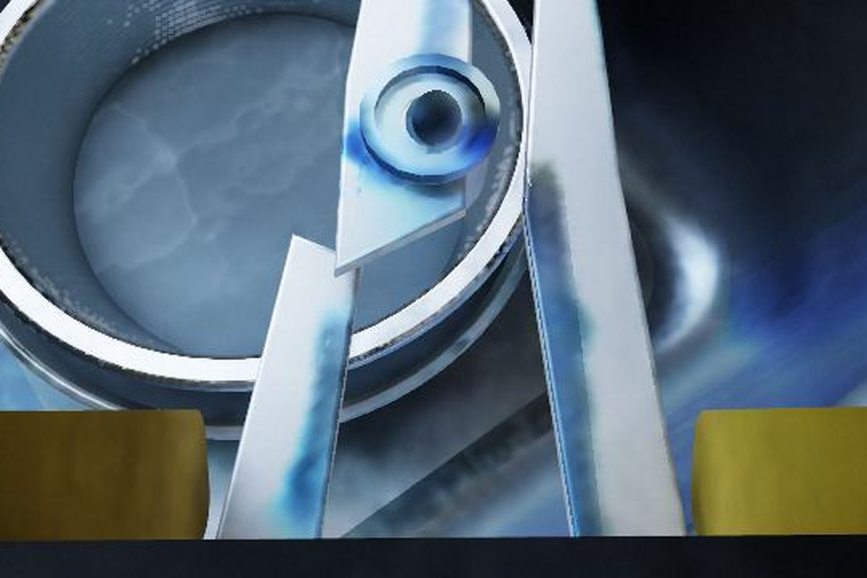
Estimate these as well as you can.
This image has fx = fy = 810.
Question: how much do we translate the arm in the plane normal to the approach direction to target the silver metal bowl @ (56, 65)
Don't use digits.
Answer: left fourteen centimetres and up five centimetres

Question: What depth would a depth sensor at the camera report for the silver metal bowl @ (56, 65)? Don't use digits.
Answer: thirty centimetres

